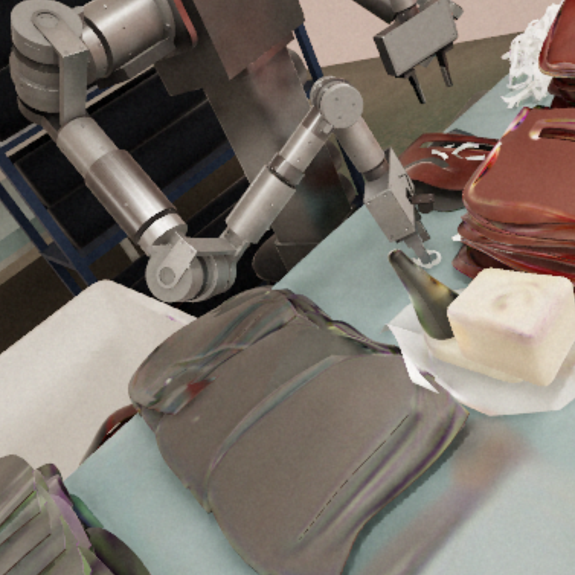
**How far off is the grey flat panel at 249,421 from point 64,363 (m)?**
around 1.01 metres

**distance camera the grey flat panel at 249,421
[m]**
around 0.83 metres

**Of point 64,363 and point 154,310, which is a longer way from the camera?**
point 64,363

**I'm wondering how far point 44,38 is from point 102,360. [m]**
around 1.09 metres

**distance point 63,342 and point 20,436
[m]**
around 0.28 metres

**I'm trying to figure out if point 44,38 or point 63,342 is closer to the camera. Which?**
point 44,38

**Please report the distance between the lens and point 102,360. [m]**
around 1.72 metres

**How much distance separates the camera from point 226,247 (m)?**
around 0.88 metres

